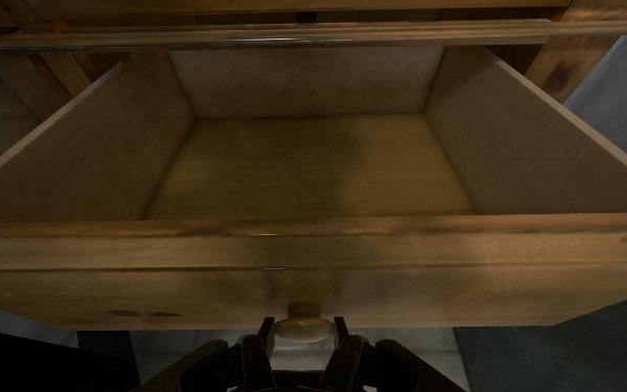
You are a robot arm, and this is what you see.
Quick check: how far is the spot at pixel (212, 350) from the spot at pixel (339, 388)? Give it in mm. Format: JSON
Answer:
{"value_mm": 74}
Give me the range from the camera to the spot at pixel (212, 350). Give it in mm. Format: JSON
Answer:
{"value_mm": 129}
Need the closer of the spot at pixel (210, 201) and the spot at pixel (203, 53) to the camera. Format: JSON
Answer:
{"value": "spot at pixel (210, 201)"}
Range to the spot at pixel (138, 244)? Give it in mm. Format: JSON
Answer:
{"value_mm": 128}
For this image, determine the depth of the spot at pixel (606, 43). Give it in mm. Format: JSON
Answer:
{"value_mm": 277}
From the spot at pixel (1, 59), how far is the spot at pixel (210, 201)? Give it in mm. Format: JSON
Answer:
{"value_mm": 273}
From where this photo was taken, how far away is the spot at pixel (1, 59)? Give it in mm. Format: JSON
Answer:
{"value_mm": 272}
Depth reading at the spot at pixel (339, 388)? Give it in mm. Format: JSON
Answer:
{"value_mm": 93}
